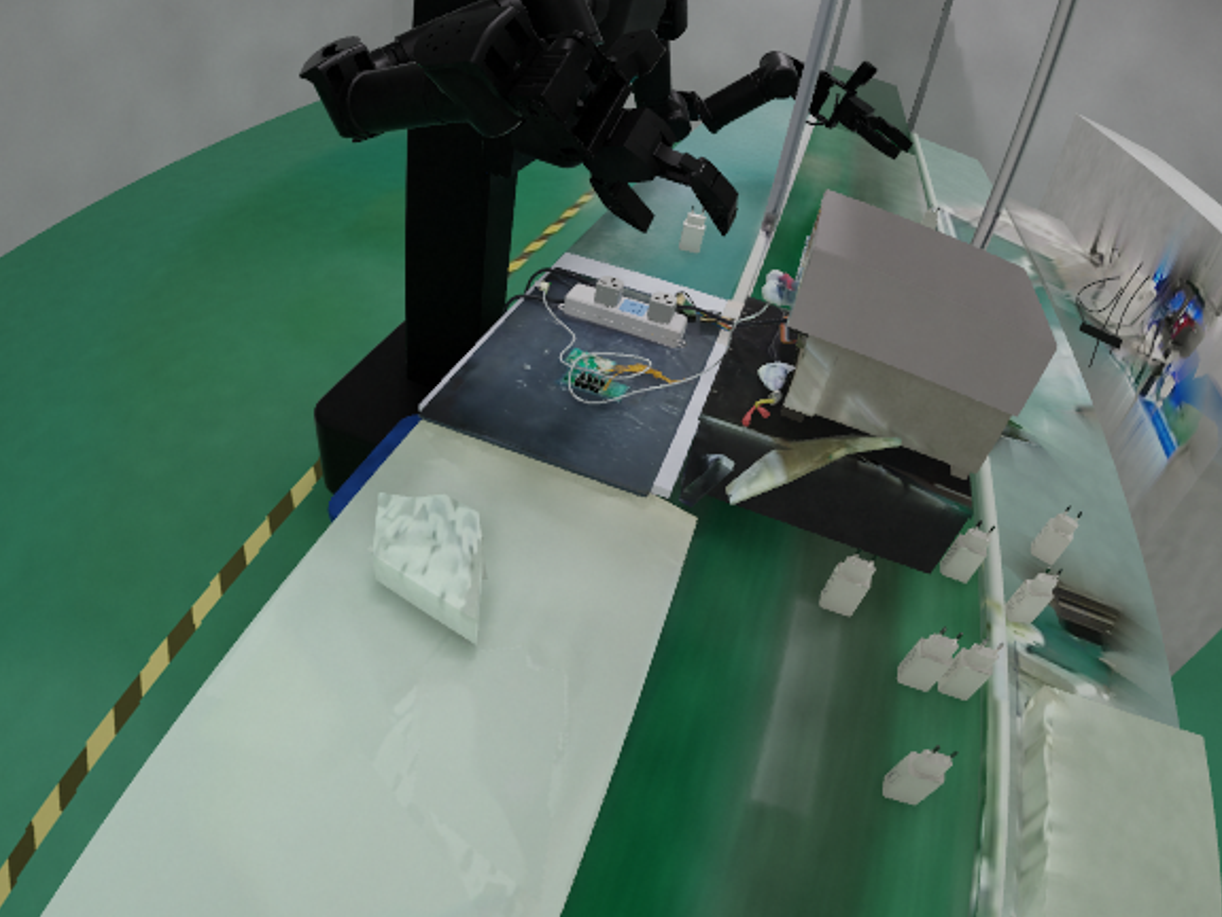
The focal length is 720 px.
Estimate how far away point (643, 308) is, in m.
1.027
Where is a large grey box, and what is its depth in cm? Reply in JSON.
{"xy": [870, 283], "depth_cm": 64.7}
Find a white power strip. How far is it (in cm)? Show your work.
Pixel: (635, 321)
Opposite edges: (564, 298), (682, 333)
Size in pixels = √((682 − 564)² + (333 − 298)²) = 123 px
Physical size ≈ 18.0 cm
Depth = focal length × physical size / size in pixels = 720 × 18.0 / 123 = 105.4 cm
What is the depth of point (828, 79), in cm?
129.9
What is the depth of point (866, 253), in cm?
66.3
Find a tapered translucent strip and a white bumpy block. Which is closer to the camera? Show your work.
Tapered translucent strip: at (747, 487), depth ≈ 76.6 cm
White bumpy block: at (412, 563), depth ≈ 64.4 cm
Compare the depths: 64.4 < 76.6
Closer to the camera: white bumpy block
